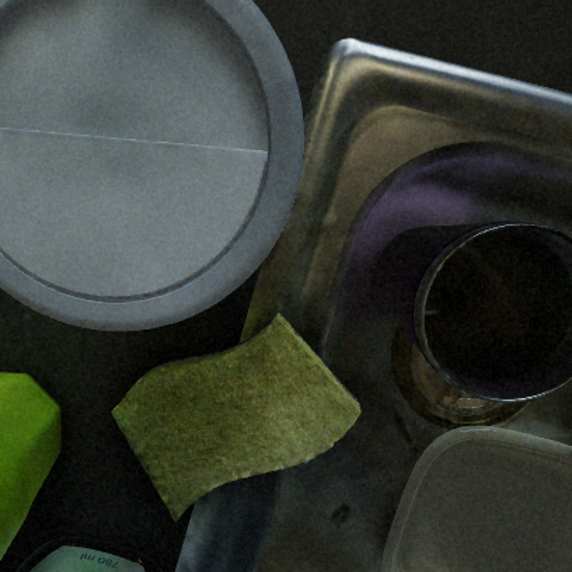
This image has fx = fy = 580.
<question>In terms of distance to the camera, which is greater: the yellow sponge at (248, 433) or pixel (94, 208)? Answer in JSON.</question>
<answer>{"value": "yellow sponge at (248, 433)"}</answer>
<question>Next, the distance between the yellow sponge at (248, 433) and pixel (94, 208). Report lengths in m. Answer in JSON.</question>
<answer>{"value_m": 0.197}</answer>
<question>Find the depth of pixel (223, 457). Report lengths in m. Answer in JSON.</question>
<answer>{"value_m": 0.292}</answer>
<question>Is pixel (504, 346) set back farther from the camera than pixel (334, 495)? Answer in JSON.</question>
<answer>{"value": false}</answer>
<question>Tell me the distance between the camera and pixel (184, 250). Report lengths in m. Answer in JSON.</question>
<answer>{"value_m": 0.117}</answer>
<question>How far is pixel (443, 418) from me, looking through this camera? Report lengths in m. Answer in JSON.</question>
<answer>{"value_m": 0.451}</answer>
<question>Estimate the real-world distance between pixel (504, 346) and pixel (334, 495). Report lengths in m. Answer in JSON.</question>
<answer>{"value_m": 0.192}</answer>
<question>For this image, determine the depth of pixel (321, 537). Report lengths in m. Answer in JSON.</question>
<answer>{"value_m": 0.454}</answer>
